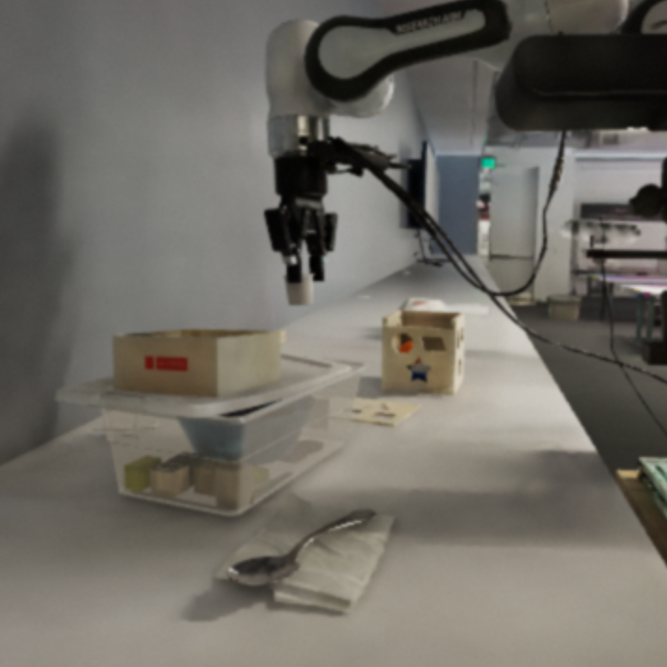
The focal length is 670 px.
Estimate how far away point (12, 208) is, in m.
0.838
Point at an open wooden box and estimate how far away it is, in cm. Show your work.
Pixel: (190, 362)
Endpoints: (112, 363), (281, 363)
Apparent size = 281 − 112 = 169 px
Actual size ≈ 18.3 cm
Distance from the camera = focal length × actual size / apparent size = 670 × 18.3 / 169 = 72.6 cm
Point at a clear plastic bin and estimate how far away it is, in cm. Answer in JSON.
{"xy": [227, 486], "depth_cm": 68.5}
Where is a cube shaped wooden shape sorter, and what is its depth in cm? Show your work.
Pixel: (439, 341)
Endpoints: (382, 350), (464, 353)
Apparent size = √((464 − 382)² + (353 − 350)²) = 82 px
Actual size ≈ 16.6 cm
Distance from the camera = focal length × actual size / apparent size = 670 × 16.6 / 82 = 135.6 cm
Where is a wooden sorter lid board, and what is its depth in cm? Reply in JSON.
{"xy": [392, 409], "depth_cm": 112.3}
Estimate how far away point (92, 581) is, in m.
0.563
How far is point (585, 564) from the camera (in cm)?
61.0
